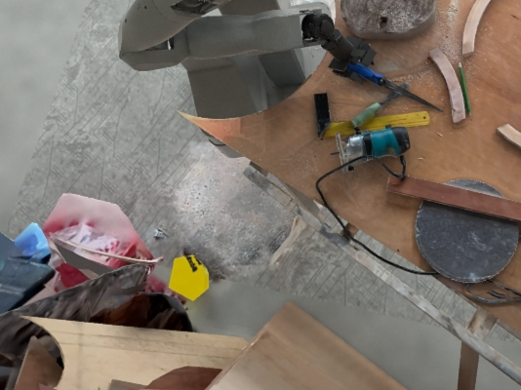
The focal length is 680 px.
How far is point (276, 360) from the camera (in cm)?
211.0
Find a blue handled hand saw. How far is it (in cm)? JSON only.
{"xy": [386, 84], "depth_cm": 184.8}
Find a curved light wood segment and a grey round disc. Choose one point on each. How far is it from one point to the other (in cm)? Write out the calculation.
Curved light wood segment: at (455, 86), depth ≈ 183.1 cm
Grey round disc: at (467, 258), depth ≈ 169.6 cm
Offset across the image ≈ 43.2 cm
Depth offset = 183.1 - 169.6 = 13.5 cm
Distance = √(offset across the image² + depth offset²) = √(43.2² + 13.5²) = 45.3 cm
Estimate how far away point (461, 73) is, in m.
1.850
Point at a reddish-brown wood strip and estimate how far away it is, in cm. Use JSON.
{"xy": [451, 196], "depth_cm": 172.7}
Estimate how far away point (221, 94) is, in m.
2.281
